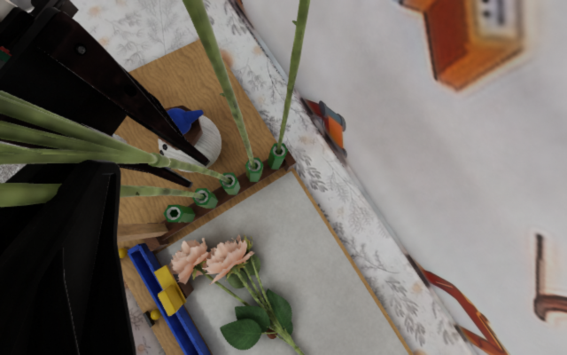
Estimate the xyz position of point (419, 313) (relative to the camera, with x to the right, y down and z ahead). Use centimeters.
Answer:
(21.4, 21.4, 41.9)

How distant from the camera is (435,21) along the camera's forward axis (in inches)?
8.05

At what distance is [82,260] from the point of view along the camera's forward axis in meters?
0.082

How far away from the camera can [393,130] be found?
314mm

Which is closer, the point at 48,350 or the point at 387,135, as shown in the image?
the point at 48,350

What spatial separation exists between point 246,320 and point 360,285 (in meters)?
0.176

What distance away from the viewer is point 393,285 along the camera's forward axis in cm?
42.2

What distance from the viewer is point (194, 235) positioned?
0.387m

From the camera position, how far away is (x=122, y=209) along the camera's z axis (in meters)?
0.381

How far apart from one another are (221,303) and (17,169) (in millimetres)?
352

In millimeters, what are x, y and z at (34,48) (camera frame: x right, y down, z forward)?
(-123, -63, 131)

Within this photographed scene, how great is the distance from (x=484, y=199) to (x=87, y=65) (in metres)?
0.330

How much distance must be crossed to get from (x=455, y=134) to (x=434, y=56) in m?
0.073

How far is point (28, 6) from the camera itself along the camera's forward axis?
0.482m

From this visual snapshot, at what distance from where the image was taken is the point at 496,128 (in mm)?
209

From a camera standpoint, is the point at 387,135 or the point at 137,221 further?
the point at 137,221

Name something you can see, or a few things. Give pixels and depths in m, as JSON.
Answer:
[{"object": "peach flower sprig", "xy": [223, 254], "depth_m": 0.338}]
